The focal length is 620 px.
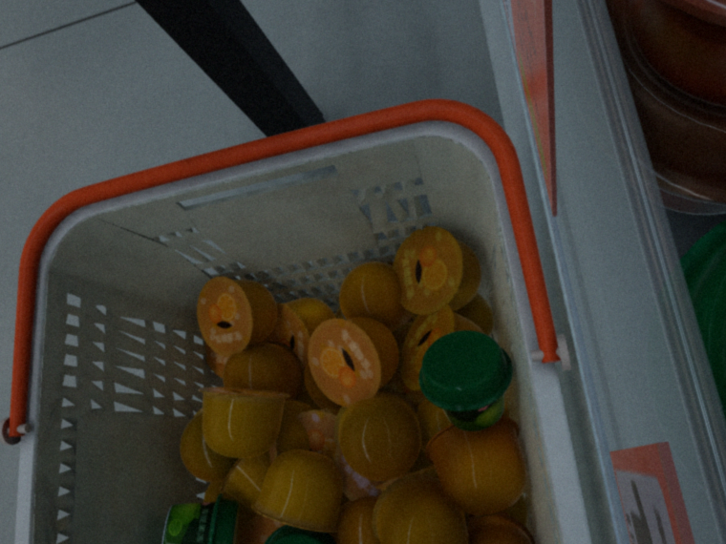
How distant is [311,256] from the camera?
1.650ft

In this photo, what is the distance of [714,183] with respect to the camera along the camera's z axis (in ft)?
0.356

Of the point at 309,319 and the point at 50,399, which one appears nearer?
the point at 50,399

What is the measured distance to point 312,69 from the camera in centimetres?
69.4

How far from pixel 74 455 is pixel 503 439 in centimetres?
28.6

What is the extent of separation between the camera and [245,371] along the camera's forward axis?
1.628ft

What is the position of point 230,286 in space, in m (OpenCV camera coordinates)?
(-0.108, 0.012, 0.504)

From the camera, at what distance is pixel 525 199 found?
0.332 m

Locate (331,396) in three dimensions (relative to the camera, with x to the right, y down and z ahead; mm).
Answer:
(-23, 93, 465)

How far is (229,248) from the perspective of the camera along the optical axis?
1.585ft

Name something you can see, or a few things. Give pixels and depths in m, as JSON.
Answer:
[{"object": "green jelly cup", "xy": [196, 534], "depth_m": 0.442}, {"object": "yellow jelly cup", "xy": [367, 446], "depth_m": 0.416}]

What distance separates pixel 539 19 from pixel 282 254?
434mm

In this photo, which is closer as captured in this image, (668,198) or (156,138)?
(668,198)

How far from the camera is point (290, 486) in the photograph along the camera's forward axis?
16.94 inches

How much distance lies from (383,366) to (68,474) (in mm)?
223

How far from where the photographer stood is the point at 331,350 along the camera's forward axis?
0.457 meters

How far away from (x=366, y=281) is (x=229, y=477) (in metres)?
0.183

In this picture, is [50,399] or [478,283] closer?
[50,399]
